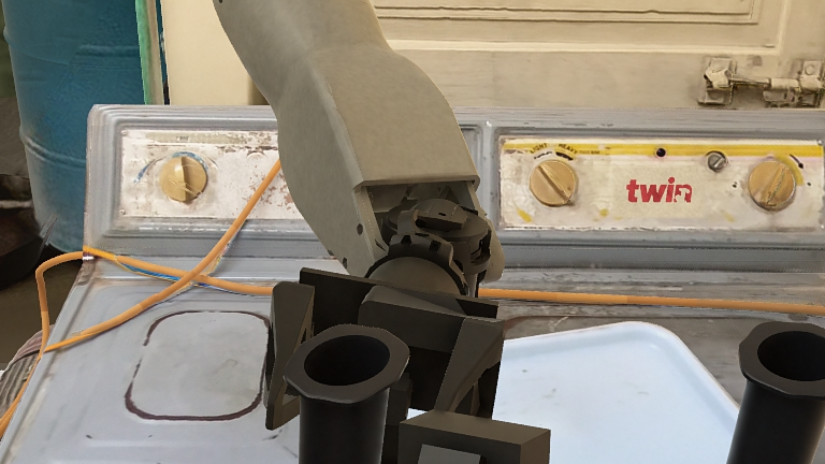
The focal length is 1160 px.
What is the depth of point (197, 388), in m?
1.063
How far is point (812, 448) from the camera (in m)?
0.468
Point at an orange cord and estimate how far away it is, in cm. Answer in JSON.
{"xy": [116, 320], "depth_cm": 115.5}
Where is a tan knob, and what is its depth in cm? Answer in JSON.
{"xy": [778, 182], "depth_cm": 128.7}
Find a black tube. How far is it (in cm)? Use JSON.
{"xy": [353, 429], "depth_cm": 43.9}
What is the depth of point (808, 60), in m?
1.439
